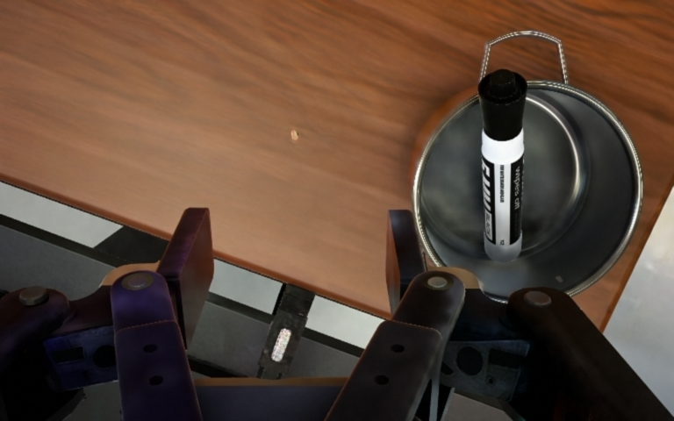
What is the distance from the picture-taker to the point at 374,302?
0.381m

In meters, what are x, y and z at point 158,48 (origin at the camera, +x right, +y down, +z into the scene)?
(-0.089, -0.081, 0.356)

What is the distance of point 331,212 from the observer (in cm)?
37.1

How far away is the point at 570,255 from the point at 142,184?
217mm

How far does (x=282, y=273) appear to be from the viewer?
37.9 centimetres

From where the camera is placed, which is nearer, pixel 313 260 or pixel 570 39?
pixel 570 39

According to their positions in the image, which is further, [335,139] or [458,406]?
[458,406]

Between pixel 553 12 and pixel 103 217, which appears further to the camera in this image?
pixel 103 217

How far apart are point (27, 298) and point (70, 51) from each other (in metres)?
0.244

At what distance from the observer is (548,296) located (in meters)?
0.147

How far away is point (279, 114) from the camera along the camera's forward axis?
0.361 m

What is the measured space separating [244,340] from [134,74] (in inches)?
6.32

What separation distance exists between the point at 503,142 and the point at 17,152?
24.7cm

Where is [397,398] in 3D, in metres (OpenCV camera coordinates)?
(0.010, 0.030, 0.114)

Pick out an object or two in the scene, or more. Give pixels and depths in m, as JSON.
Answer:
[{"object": "black clamp", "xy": [277, 339], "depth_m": 0.361}]

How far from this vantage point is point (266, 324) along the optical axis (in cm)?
40.8

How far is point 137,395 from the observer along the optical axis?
11.6 cm

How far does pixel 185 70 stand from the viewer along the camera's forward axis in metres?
0.358
